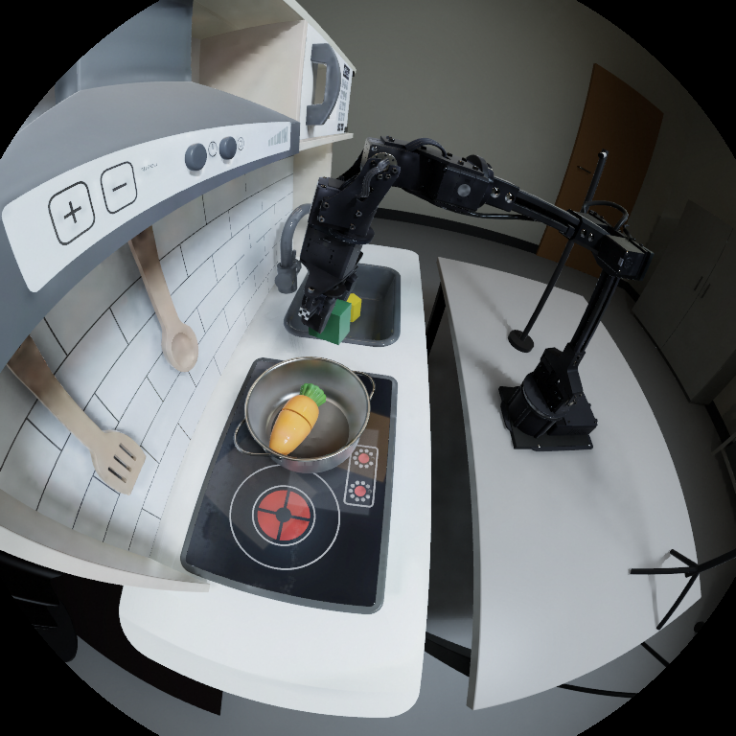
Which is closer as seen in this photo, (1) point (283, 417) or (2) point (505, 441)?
(1) point (283, 417)

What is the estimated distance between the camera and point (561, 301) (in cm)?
85.2

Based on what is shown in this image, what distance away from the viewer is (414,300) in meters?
0.506

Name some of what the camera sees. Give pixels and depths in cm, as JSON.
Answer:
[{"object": "wooden spoon", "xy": [182, 349], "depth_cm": 22.7}, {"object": "microwave door", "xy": [316, 122], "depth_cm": 20.4}, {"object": "tap spout", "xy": [303, 208], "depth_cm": 41.8}, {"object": "wooden slotted spatula", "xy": [37, 379], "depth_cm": 7.8}, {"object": "carrot", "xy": [299, 419], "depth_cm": 27.3}]

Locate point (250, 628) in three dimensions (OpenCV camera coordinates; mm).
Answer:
(-101, 224, 165)

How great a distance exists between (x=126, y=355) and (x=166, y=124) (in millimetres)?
177

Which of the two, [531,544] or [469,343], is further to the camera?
[469,343]

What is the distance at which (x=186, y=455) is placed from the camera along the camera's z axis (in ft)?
0.879

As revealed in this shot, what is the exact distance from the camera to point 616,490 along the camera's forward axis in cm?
39.2

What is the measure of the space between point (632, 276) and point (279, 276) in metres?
0.497

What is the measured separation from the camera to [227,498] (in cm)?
24.3

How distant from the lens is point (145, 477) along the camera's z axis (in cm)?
19.8

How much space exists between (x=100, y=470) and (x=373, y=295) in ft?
1.821

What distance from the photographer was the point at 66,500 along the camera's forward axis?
104 millimetres

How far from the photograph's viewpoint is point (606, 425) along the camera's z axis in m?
0.501

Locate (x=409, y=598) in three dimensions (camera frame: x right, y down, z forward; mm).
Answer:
(37, 206, 202)

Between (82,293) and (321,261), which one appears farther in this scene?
(321,261)

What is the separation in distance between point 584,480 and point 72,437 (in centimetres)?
68.4
